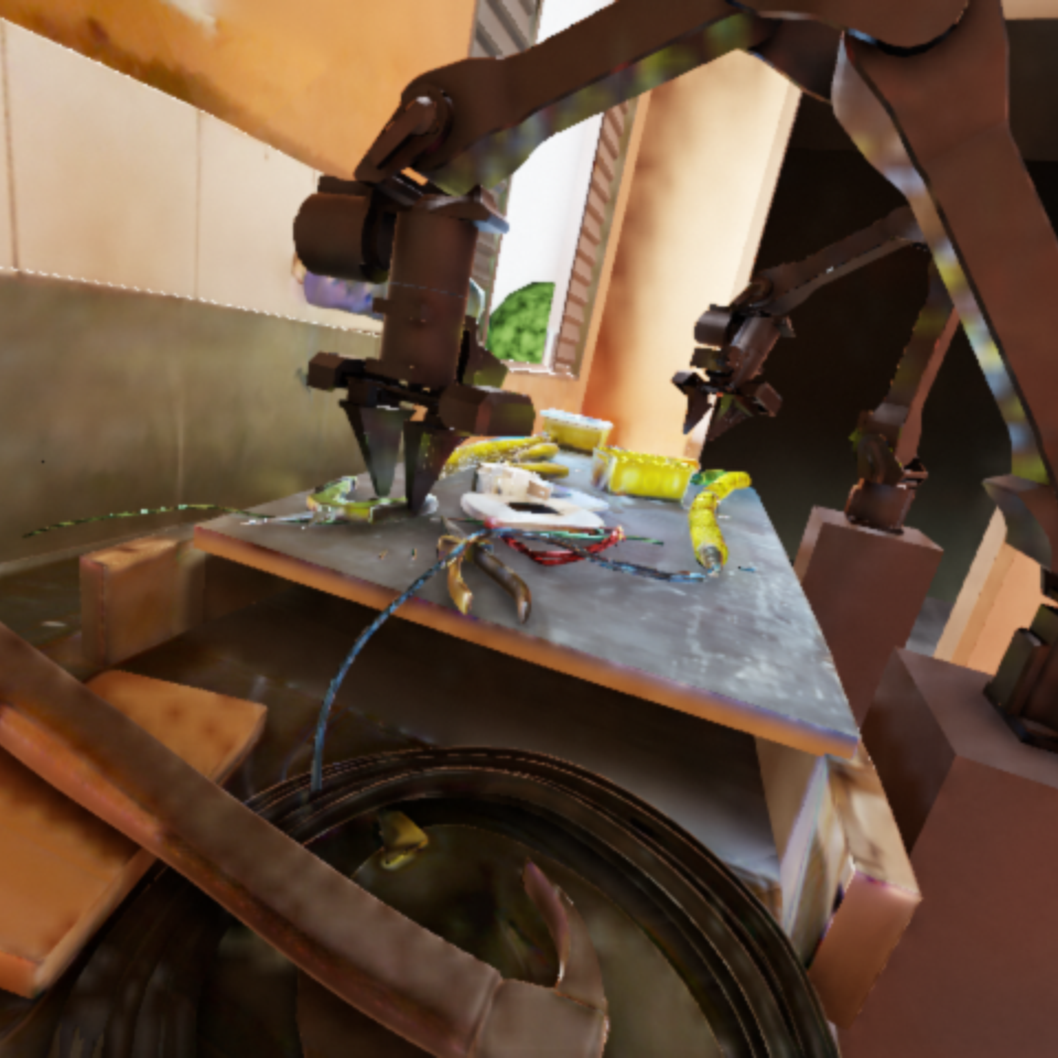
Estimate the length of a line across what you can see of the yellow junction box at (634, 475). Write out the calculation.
Physical size ≈ 11.9 cm
Edges: (591, 469), (689, 483)
Apparent size = √((689 - 591)² + (483 - 469)²) = 99 px
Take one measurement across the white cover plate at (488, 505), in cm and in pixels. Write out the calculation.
Physical size ≈ 12.5 cm
Edges: (463, 508), (601, 519)
Apparent size = √((601 - 463)² + (519 - 508)²) = 138 px
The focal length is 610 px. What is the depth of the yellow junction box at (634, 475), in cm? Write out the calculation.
Depth = focal length · physical size / apparent size = 610 · 11.9 / 99 = 73.3 cm
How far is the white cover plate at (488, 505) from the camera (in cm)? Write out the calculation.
Depth = focal length · physical size / apparent size = 610 · 12.5 / 138 = 55.3 cm
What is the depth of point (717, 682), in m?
0.310
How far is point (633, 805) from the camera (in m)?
0.296
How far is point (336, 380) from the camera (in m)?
0.465
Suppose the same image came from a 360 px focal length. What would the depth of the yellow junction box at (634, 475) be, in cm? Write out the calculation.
Depth = focal length · physical size / apparent size = 360 · 11.9 / 99 = 43.3 cm
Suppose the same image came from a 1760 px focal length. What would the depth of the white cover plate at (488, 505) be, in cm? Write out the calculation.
Depth = focal length · physical size / apparent size = 1760 · 12.5 / 138 = 159.4 cm
